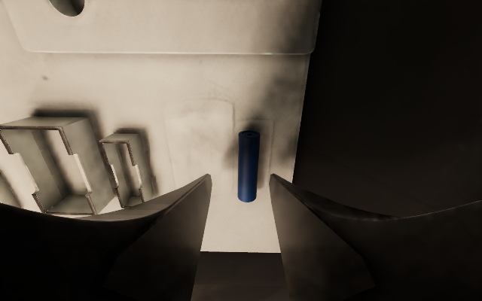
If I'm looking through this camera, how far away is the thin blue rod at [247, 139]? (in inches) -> Roughly 4.6 inches from the viewpoint.
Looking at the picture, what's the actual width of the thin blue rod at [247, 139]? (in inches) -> Just about 0.5 inches.
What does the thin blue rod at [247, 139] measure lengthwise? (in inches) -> I'd guess 2.0 inches.
